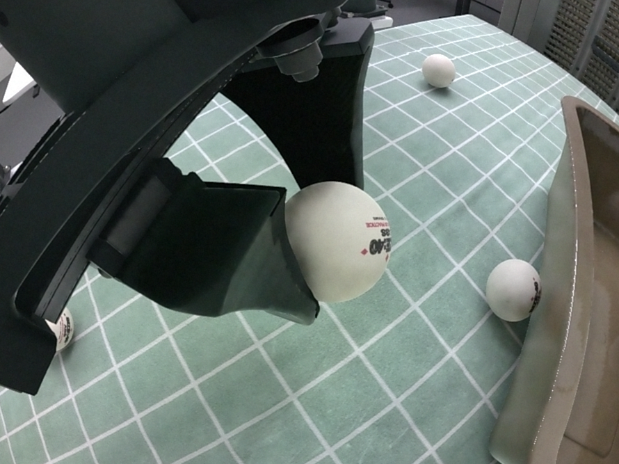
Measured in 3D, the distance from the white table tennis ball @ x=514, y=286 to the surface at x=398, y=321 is 0.077 metres.
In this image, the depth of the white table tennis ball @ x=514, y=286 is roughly 0.159 metres.
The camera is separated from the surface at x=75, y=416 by 0.146 metres.
